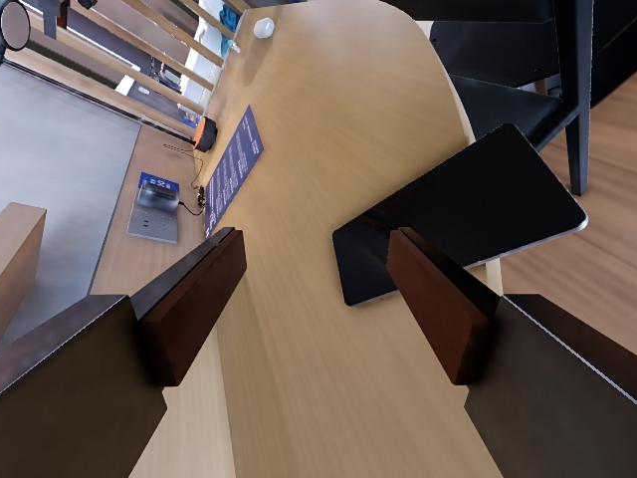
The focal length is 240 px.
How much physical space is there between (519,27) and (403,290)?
91.4 centimetres

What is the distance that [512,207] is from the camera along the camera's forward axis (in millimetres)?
137

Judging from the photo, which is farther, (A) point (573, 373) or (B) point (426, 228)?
(B) point (426, 228)

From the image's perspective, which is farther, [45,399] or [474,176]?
[474,176]

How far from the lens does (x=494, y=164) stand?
0.148 metres

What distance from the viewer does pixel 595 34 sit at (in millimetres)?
488

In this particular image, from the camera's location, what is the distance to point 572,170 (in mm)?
569

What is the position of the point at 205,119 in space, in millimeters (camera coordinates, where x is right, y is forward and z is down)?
(-337, 712, -359)

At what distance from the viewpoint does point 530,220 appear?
12.9 cm

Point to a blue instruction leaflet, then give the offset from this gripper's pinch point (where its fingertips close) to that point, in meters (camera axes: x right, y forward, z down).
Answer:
[239,147], offset (-0.181, 0.463, -0.213)

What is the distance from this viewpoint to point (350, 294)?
0.209 m

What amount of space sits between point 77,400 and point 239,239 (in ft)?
0.173

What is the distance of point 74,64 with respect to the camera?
97.0 cm

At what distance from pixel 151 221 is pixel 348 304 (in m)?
0.516

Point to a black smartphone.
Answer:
(489, 211)

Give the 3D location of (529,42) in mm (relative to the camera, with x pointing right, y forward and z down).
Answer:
(520, 577, -484)

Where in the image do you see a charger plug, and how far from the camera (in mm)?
(160, 201), 555 mm

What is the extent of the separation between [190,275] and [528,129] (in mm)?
593

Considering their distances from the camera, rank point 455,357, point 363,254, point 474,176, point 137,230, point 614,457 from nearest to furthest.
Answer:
1. point 614,457
2. point 455,357
3. point 474,176
4. point 363,254
5. point 137,230

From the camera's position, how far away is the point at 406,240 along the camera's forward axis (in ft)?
0.234
